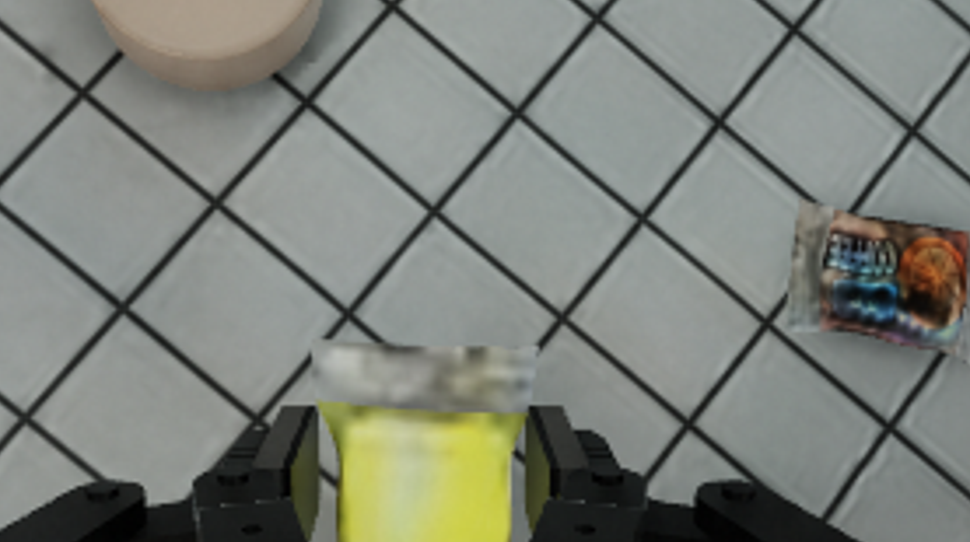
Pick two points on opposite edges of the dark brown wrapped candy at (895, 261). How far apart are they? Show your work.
Physical size ≈ 3.5 cm
Endpoints: (881, 338), (903, 220)
Size in the image = √((903 - 881)² + (338 - 220)²) = 120 px
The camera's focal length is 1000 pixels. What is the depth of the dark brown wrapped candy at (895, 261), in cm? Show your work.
Distance = focal length · physical size / size in the image = 1000 · 3.5 / 120 = 29.2 cm
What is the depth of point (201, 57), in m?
0.255
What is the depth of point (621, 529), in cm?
12.2
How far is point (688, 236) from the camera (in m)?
0.291
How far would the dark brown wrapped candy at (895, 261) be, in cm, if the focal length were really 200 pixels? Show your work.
Distance = focal length · physical size / size in the image = 200 · 3.5 / 120 = 5.8 cm
